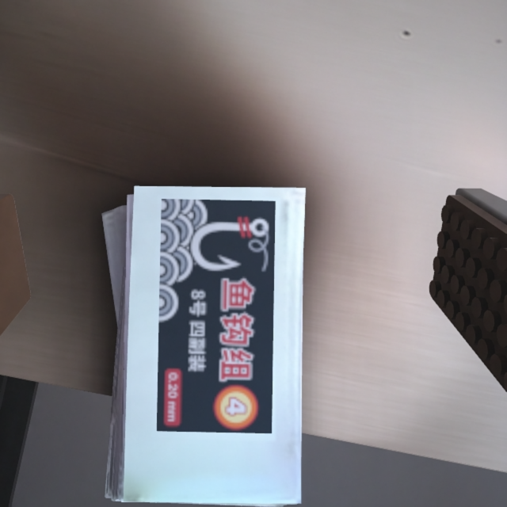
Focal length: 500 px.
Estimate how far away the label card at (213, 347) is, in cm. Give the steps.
Actual span ~ 8.2 cm
Edges: (212, 502), (216, 187)
Span in pixels = sqrt((216 - 212)**2 + (502 - 187)**2) = 315 px
Distance = focal length * actual span / span in pixels = 500 * 8.2 / 315 = 13.0 cm
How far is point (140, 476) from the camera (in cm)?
12.9
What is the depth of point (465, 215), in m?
0.081
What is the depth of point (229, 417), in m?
0.129
